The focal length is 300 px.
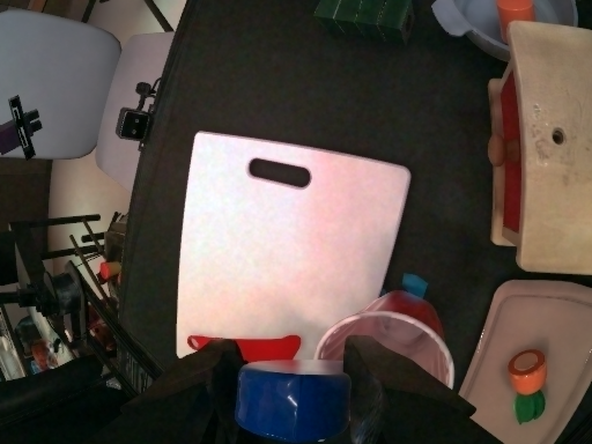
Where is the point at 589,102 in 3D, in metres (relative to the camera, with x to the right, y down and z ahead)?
(0.166, -0.068, 0.100)

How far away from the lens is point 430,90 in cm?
24.1

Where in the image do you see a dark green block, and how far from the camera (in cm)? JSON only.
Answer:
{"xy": [322, 14], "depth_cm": 24.1}

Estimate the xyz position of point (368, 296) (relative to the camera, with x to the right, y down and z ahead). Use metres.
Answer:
(0.071, 0.074, 0.283)

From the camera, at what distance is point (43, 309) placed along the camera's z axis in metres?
0.47

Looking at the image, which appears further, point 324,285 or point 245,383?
point 324,285

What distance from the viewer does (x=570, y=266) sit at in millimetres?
116

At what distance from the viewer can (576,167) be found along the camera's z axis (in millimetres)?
110

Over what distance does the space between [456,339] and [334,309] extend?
13.1 cm

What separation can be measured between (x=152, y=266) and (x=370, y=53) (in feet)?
1.46

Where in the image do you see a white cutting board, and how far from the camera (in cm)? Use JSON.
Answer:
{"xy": [305, 248], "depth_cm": 31.0}

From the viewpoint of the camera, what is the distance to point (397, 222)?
0.26m

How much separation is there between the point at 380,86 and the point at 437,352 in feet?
0.82

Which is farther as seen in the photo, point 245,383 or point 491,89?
point 491,89

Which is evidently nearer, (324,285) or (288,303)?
(324,285)

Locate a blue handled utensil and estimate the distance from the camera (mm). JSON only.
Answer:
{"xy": [296, 386], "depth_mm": 46}

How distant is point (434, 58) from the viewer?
9.24 inches

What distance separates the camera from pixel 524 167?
0.13 m

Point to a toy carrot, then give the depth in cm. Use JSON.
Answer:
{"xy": [526, 374], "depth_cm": 18.2}

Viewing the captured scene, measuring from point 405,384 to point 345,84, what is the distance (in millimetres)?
289

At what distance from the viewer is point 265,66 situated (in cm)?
32.1
